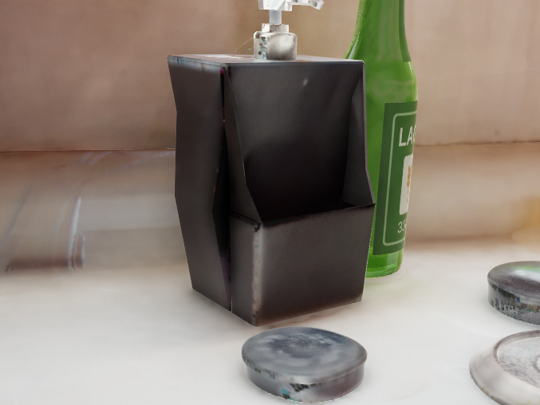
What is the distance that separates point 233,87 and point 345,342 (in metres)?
0.155

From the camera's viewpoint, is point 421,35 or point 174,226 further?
point 421,35

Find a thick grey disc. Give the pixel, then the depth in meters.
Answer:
[530, 296], 0.484 meters

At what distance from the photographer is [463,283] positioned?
55.7 centimetres

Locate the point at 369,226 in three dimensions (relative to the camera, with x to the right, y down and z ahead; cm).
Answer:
(6.2, 1.5, 50.5)

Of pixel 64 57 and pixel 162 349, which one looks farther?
pixel 64 57

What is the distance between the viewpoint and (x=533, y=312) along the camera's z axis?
0.484 m

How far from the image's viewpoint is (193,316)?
1.618ft

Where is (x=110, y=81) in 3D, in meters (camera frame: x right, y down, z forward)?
(-0.113, -0.086, 0.585)

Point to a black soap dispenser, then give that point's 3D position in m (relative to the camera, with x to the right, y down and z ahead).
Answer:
[252, 210], at (-0.010, 0.004, 0.460)

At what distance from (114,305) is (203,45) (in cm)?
20.4

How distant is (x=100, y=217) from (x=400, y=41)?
0.242 m

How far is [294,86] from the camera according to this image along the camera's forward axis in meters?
0.484

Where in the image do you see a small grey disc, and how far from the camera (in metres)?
[276,351], 0.411 metres

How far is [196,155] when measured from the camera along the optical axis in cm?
49.4

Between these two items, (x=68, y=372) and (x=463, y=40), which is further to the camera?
(x=463, y=40)

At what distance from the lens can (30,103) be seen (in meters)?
0.575

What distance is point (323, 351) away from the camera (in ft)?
1.347

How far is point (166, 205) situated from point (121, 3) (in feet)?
0.478

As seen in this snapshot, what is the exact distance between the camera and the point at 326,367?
0.396m
